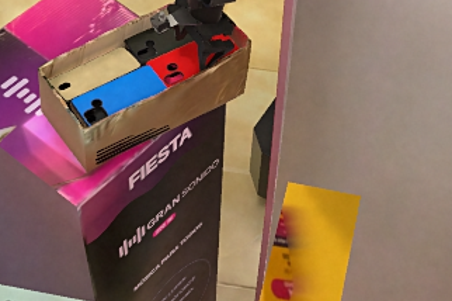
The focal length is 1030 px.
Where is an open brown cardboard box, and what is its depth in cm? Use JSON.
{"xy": [153, 110], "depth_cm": 181.3}
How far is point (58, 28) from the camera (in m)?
2.055
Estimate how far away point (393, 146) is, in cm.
164.6
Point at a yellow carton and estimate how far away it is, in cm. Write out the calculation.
Position in the image: (317, 235)
Edge pixels: (266, 272), (343, 287)
Size in the image = √((343 − 266)² + (287 − 272)²) = 78 px
True size ≈ 10.3 cm
Depth = focal length × true size / size in the image = 1030 × 10.3 / 78 = 136.0 cm
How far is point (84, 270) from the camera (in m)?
1.988
